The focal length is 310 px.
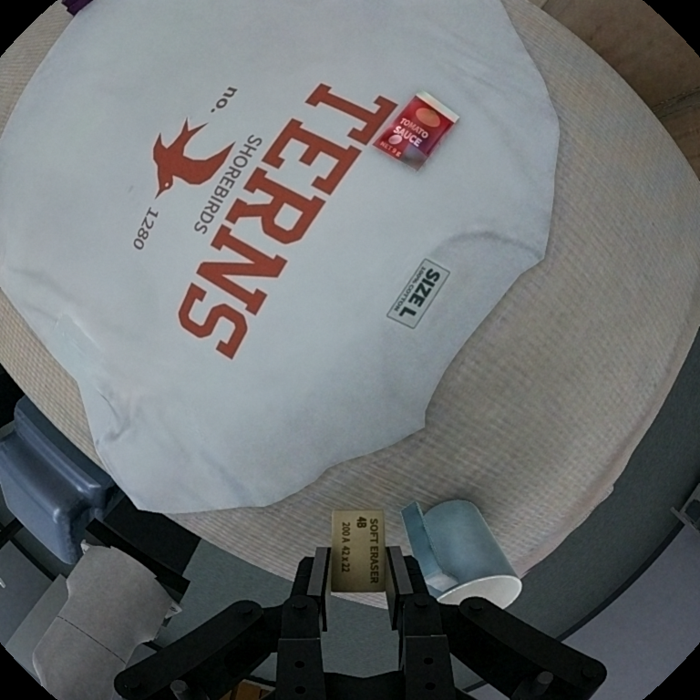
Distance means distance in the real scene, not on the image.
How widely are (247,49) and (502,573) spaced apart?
467 millimetres

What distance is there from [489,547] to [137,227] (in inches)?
15.55

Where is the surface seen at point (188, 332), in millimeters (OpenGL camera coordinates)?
(-132, 14, -233)

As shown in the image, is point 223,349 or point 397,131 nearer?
point 397,131

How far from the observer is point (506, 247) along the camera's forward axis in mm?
213

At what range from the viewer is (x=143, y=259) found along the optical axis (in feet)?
0.717

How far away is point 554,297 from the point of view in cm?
22.3

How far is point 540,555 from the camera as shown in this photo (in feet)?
0.984

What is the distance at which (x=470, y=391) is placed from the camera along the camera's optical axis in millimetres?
244

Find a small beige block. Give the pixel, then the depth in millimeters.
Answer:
(361, 534), 129 millimeters

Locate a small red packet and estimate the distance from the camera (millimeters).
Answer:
[413, 149], 192 millimeters

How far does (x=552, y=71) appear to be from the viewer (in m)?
0.169

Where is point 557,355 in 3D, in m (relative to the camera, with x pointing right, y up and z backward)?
(0.182, -0.004, -0.235)

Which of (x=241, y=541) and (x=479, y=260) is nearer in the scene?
(x=479, y=260)

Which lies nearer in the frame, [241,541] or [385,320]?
[385,320]

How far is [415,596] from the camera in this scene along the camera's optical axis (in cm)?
8.5

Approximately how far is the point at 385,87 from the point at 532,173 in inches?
5.36

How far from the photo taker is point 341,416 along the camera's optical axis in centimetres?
24.8

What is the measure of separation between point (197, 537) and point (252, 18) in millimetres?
660
